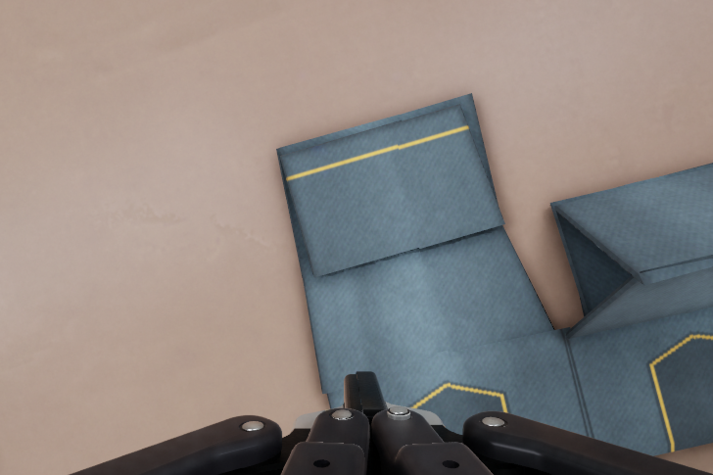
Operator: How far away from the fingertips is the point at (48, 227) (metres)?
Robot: That's about 0.267 m.
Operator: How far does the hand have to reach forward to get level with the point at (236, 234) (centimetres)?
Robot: The point at (236, 234) is 15.4 cm ahead.
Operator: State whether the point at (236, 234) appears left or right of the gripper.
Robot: I'd say left.
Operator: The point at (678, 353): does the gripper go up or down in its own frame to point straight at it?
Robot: It's down in the gripper's frame.
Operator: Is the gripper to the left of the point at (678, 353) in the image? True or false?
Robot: True.
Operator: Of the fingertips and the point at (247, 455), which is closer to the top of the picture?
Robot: The fingertips are closer to the top edge than the point at (247, 455).
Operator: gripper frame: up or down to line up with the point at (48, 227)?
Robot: Move up.
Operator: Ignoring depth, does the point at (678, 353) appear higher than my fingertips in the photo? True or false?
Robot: True.
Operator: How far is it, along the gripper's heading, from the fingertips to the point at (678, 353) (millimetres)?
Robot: Around 134 mm to go.
